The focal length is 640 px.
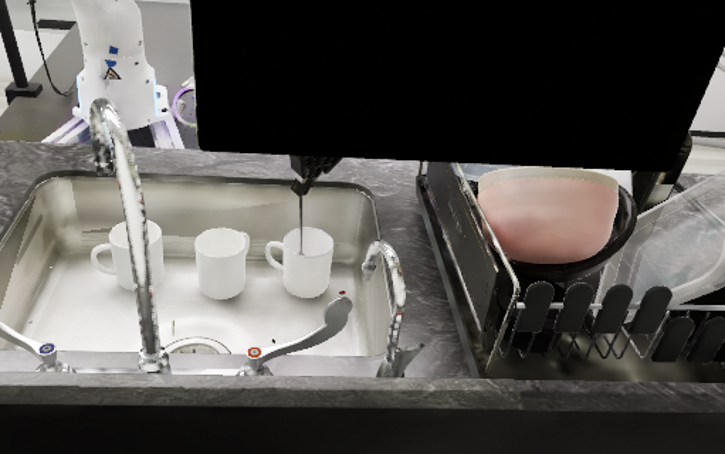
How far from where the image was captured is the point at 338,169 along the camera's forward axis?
3.594ft

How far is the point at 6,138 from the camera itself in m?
1.311

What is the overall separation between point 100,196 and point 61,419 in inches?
22.55

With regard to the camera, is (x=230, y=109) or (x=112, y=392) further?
(x=112, y=392)

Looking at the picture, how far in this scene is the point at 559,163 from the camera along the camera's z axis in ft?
1.440

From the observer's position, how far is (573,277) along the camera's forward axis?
0.726 meters

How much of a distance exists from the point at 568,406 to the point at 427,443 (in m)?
0.131

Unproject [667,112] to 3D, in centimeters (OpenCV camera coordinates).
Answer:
(19.7, -7.4, 42.3)

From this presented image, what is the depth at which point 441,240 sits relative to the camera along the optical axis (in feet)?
3.024

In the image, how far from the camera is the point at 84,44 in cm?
116.3

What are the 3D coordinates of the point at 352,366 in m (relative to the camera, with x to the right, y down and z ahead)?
(-0.011, 0.159, 0.730)

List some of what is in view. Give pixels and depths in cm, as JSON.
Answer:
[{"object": "white mug", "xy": [223, 277], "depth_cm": 97.6}, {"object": "tap spout", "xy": [102, 122], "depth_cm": 53.4}, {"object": "bowl", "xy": [524, 226], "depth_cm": 66.8}]

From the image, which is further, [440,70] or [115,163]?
[115,163]

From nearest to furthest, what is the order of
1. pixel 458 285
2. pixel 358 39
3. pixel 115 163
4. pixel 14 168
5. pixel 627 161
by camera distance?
1. pixel 358 39
2. pixel 627 161
3. pixel 115 163
4. pixel 458 285
5. pixel 14 168

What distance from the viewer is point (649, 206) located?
0.815 meters

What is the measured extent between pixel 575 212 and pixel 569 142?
24.3 centimetres

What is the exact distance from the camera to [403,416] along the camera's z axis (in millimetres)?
565

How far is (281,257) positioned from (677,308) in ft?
2.123
